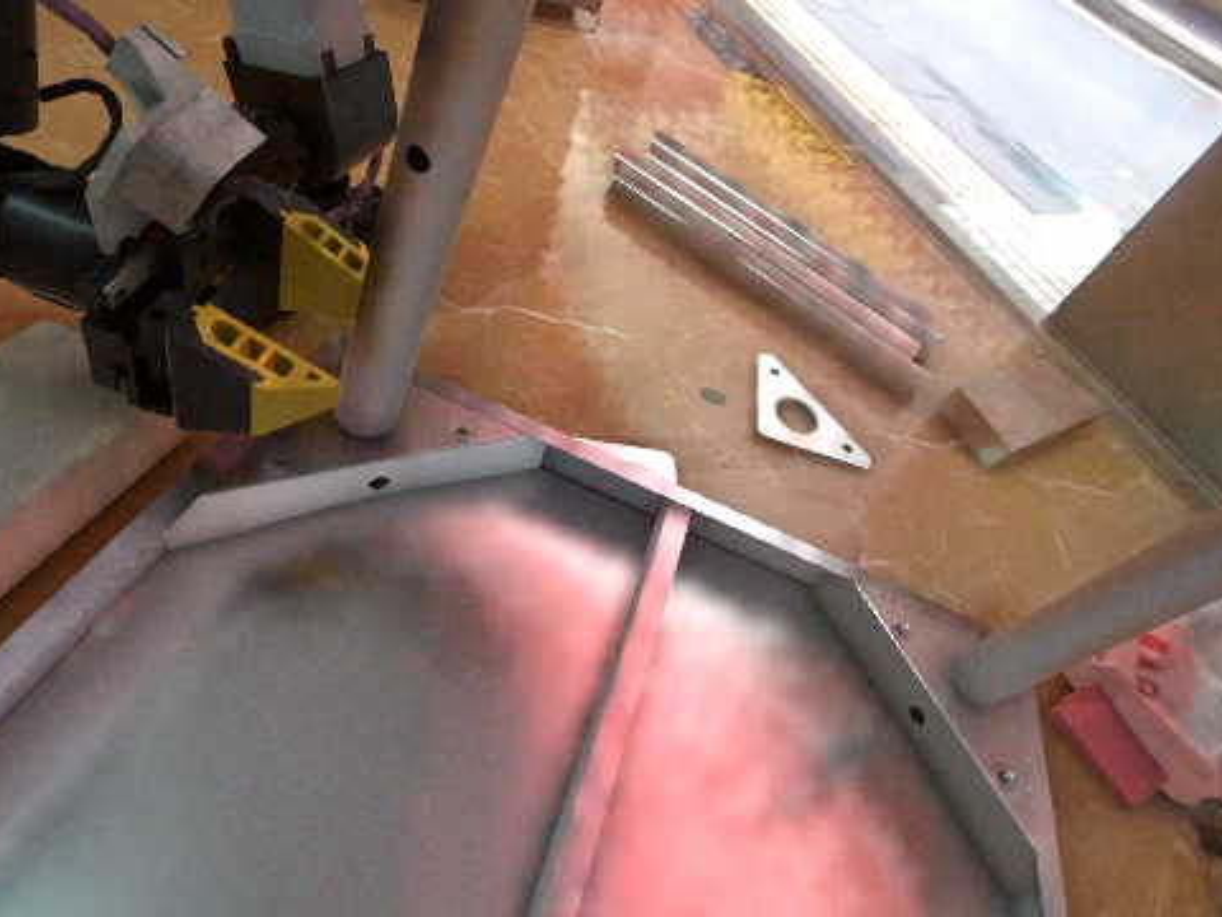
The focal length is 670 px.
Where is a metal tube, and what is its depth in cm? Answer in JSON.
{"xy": [856, 347], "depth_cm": 65.1}
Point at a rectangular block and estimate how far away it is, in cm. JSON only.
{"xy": [1027, 411], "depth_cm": 64.9}
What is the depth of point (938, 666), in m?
0.418
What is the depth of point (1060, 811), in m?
0.430
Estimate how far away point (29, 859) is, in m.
0.255
